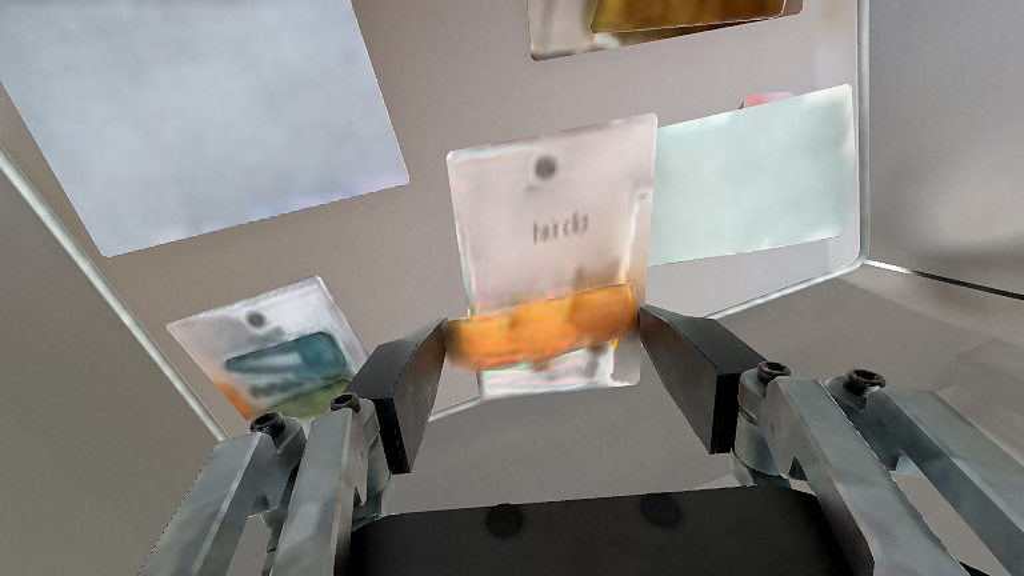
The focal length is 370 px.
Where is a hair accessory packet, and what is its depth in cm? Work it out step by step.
Pixel: (799, 167)
Opposite edges: (739, 108), (760, 249)
Size in pixels = √((760 - 739)² + (249 - 108)²) = 143 px
Real size ≈ 5.7 cm
Distance = focal length × real size / size in pixels = 370 × 5.7 / 143 = 14.7 cm
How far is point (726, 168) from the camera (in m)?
0.145
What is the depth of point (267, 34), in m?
0.111
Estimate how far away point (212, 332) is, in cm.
14.2
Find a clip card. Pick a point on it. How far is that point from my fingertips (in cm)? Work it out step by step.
Where the fingertips would meet: pixel (538, 314), depth ≈ 13.8 cm
Clip card: pixel (535, 270), depth ≈ 11.8 cm
Forward = object depth - fingertip depth = 11.8 - 13.8 = -2.0 cm
Right of the fingertips ≈ -0.2 cm
Down from the fingertips ≈ -1.5 cm
Distance = √(forward² + right² + down²) = √((-2.0)² + (-0.2)² + (-1.5)²) = 2.5 cm
